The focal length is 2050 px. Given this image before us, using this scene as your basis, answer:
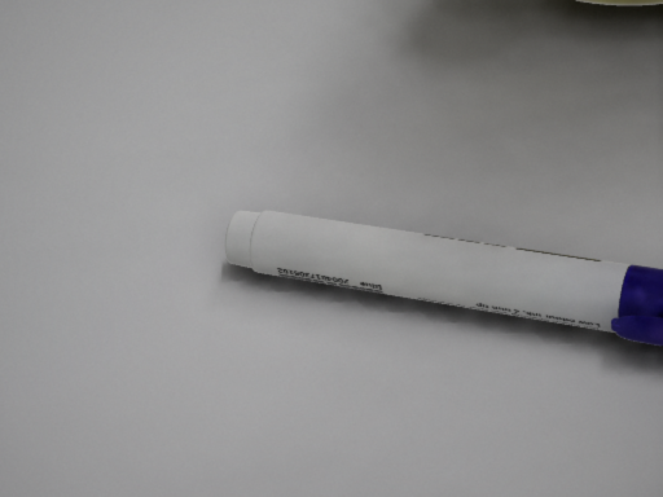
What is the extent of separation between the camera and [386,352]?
1.493ft

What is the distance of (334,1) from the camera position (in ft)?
1.880

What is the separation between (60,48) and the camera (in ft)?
1.843

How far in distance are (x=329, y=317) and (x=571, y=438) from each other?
0.218 ft

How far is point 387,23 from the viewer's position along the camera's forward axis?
0.563 meters

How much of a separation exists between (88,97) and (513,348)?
0.150m

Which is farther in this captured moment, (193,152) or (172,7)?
(172,7)

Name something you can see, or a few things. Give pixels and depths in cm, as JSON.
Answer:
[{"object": "whiteboard marker", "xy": [308, 246], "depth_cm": 46.5}]

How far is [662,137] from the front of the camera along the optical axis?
51.3 centimetres

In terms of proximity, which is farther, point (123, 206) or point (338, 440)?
point (123, 206)

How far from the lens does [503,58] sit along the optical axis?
54.6 cm

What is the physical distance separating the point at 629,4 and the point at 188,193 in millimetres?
128

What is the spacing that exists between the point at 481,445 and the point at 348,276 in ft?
0.183

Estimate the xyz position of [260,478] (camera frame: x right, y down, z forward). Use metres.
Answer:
(-0.015, 0.048, 0.426)

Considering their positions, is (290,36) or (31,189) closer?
(31,189)

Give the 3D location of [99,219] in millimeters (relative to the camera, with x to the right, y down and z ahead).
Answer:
(-57, -7, 500)

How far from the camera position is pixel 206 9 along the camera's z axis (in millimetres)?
574

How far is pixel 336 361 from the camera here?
454 mm
